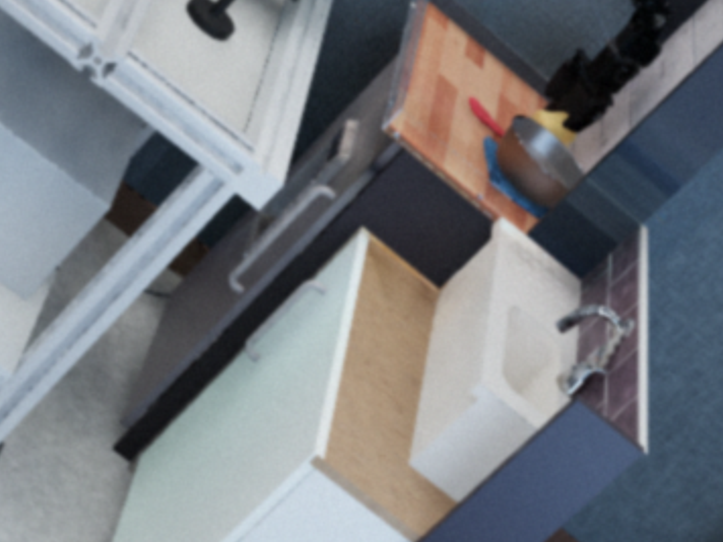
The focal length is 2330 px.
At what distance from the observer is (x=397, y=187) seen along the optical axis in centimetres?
262.9

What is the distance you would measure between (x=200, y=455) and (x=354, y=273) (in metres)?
0.266

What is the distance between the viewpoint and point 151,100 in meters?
2.293

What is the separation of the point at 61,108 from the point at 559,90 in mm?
644

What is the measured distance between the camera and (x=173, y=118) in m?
2.300

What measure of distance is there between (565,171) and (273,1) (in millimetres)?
399

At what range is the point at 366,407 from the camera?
7.776 feet

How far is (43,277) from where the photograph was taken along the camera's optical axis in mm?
2537

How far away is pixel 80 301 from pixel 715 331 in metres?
1.107

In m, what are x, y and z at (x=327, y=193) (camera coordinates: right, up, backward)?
(-0.038, 0.089, -2.674)

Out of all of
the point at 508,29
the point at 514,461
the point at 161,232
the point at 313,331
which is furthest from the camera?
the point at 508,29

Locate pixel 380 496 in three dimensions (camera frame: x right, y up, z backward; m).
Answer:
(0.019, -0.219, -2.266)

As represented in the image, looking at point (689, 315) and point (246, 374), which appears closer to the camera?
point (246, 374)

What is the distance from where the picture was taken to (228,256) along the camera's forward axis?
2.959 metres

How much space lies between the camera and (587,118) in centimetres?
282.1

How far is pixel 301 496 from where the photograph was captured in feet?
7.416

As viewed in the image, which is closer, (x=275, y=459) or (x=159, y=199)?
(x=275, y=459)
